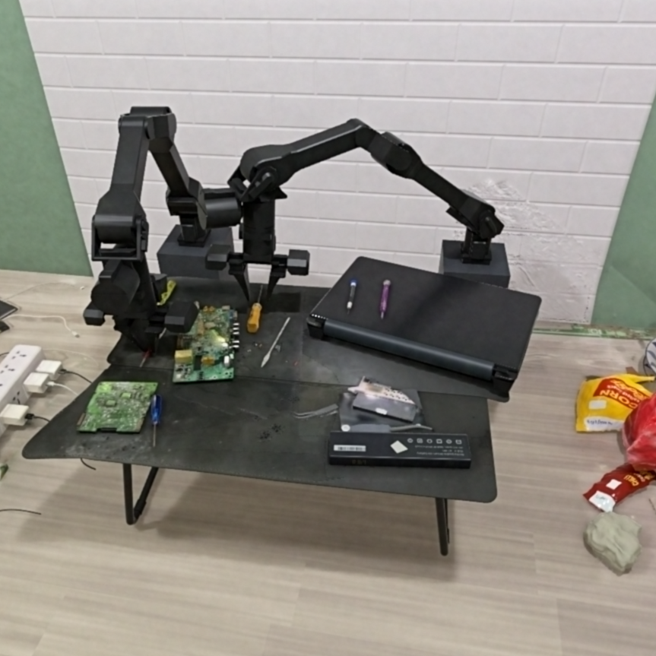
<question>depth from camera for the white power strip near (3, 385)</question>
<answer>1.38 metres.</answer>
<question>Report the depth value at the small green circuit board near (100, 413).</question>
<answer>It's 0.98 metres away.</answer>
<question>what depth is the point at (188, 208) at</question>
<answer>The depth is 1.33 metres.</answer>
<question>which is nearer, the point at (190, 224) or the point at (125, 413)</question>
<answer>That would be the point at (125, 413).</answer>
